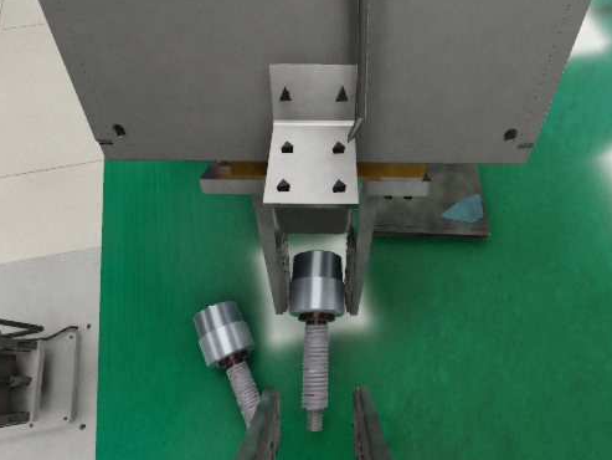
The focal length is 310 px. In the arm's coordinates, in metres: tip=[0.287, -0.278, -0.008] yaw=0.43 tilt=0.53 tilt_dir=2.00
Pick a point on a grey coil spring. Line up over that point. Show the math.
Grey coil spring: at (314, 342)
Going straight down, the gripper lands at: (317, 408)
Offset right in the picture ≈ -0.002 m
Offset up in the picture ≈ 0.033 m
Picture right, in the arm's axes = (cos(yaw), sin(yaw)) = (cos(0.43), sin(0.43)) = (0.909, 0.417)
Picture up, in the arm's axes = (-sin(yaw), cos(yaw)) = (-0.417, 0.909)
Move = offset right * picture right + offset up * picture up = -0.002 * (0.909, 0.417) + 0.033 * (-0.417, 0.909) = (-0.016, 0.029) m
Target = tip + move = (0.287, -0.278) + (-0.016, 0.029) = (0.271, -0.249) m
Distance to move = sqrt((-0.016)^2 + 0.029^2) = 0.033 m
Lined up before moving (within 0.02 m)? 0.033 >= 0.02, so no
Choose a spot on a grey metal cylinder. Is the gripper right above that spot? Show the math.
Grey metal cylinder: at (221, 348)
Going straight down, the gripper lands at: (317, 408)
Offset right in the picture ≈ -0.059 m
Offset up in the picture ≈ 0.030 m
Picture right, in the arm's axes = (cos(yaw), sin(yaw)) = (cos(0.43), sin(0.43)) = (0.909, 0.417)
Picture up, in the arm's axes = (-sin(yaw), cos(yaw)) = (-0.417, 0.909)
Move = offset right * picture right + offset up * picture up = -0.059 * (0.909, 0.417) + 0.030 * (-0.417, 0.909) = (-0.066, 0.003) m
Target = tip + move = (0.287, -0.278) + (-0.066, 0.003) = (0.221, -0.275) m
Distance to move = sqrt((-0.066)^2 + 0.003^2) = 0.066 m
Lined up (within 0.02 m)? 0.066 >= 0.02, so no
